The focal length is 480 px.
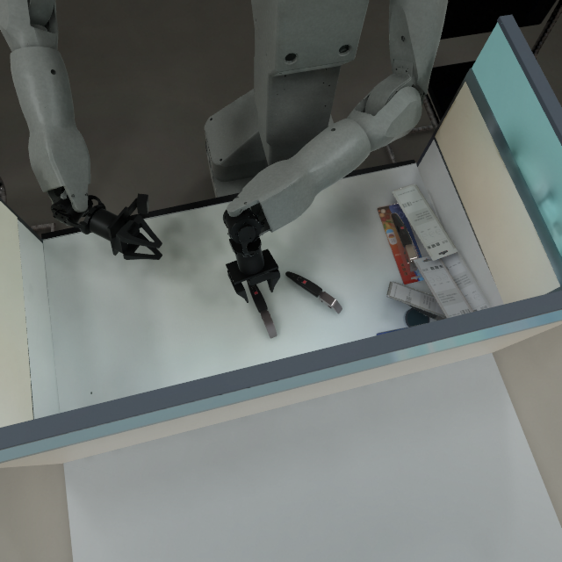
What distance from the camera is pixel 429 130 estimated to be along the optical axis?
2.229m

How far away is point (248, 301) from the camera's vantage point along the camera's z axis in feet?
3.609

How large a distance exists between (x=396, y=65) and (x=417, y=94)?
0.080 meters

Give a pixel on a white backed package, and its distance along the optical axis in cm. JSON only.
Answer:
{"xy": [454, 265], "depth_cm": 116.8}

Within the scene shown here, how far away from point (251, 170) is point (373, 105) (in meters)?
0.831

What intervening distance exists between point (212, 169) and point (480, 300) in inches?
44.99

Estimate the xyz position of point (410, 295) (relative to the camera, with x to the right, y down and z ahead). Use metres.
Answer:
(0.311, 0.035, 1.143)

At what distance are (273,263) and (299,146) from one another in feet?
1.760

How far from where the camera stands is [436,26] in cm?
94.9

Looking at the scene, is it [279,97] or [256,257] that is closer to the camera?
[256,257]

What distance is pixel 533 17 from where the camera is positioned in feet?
5.482

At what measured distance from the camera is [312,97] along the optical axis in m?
1.237

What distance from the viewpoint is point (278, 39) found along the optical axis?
96.0cm

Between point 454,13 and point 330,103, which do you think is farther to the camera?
point 454,13

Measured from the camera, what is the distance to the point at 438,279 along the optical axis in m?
1.139

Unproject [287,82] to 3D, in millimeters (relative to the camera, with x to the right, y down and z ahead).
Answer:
(16, -485, 1161)

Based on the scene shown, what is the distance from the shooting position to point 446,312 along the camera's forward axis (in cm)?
108.6

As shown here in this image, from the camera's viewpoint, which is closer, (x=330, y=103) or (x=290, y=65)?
(x=290, y=65)
